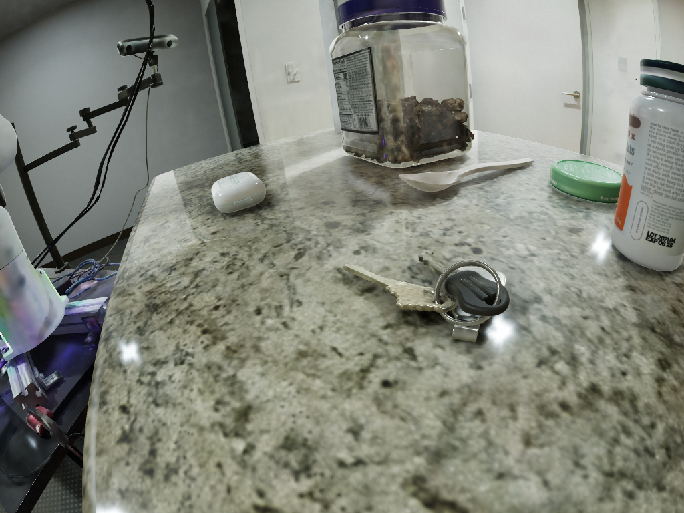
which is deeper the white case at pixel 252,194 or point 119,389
the white case at pixel 252,194
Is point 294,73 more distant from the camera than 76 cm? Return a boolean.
true
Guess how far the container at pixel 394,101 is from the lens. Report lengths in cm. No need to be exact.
26 cm
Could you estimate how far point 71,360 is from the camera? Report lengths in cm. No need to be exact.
41 cm
